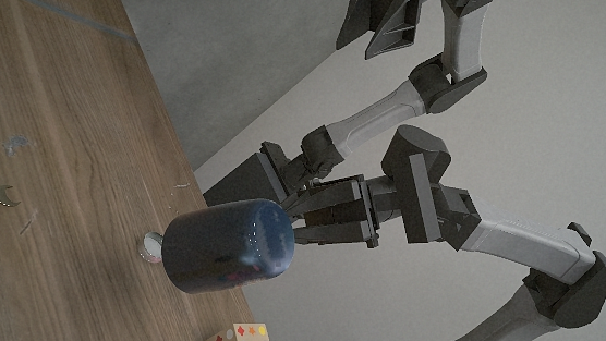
From the viewpoint of this photo, the dark blue cup located at 213,233 is 0.381m away.
Of the spot at 326,22 and the spot at 169,125, the one sitting further away is the spot at 326,22.
In the depth comparison of the spot at 167,259 and the spot at 114,186, the closer one is the spot at 167,259.
Of the spot at 14,177 and the spot at 243,38, nearest the camera position is the spot at 14,177.
Measured from the camera, the spot at 166,267 is 0.406m away.
